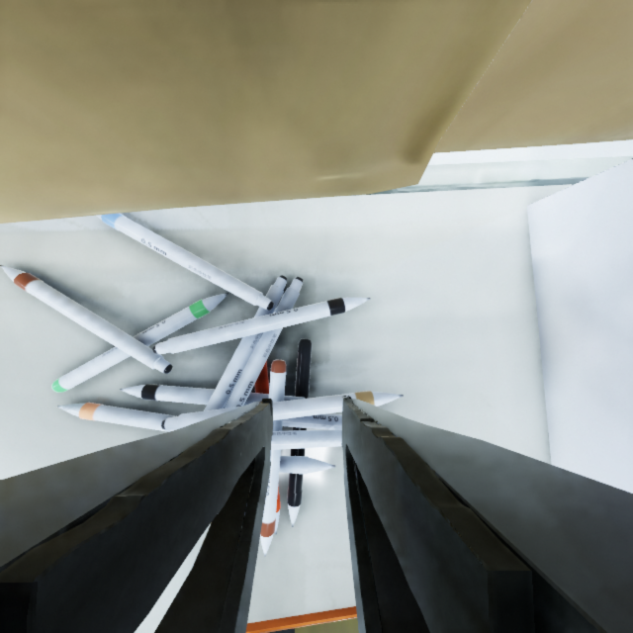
### how far is it the pen @ (232,372) to the white marker @ (173,322)
Answer in m.
0.052 metres

### Measure the straight-line distance from pixel (274,458) to pixel (287,55). Answer in m.
0.182 metres

### Pixel (624,495) closer than the white marker @ (173,322)?
yes

### Could you estimate how far pixel (328,333) is from the camera? Answer in m.
0.192 metres

### Could you check if the pen @ (232,372) is closer to the camera than 0.3 metres?
yes

### Estimate how far from the lens pixel (287,55) is. Answer in m.
0.071 metres

### Tell me the distance from the camera to pixel (467,209). Answer in m.
0.197 metres

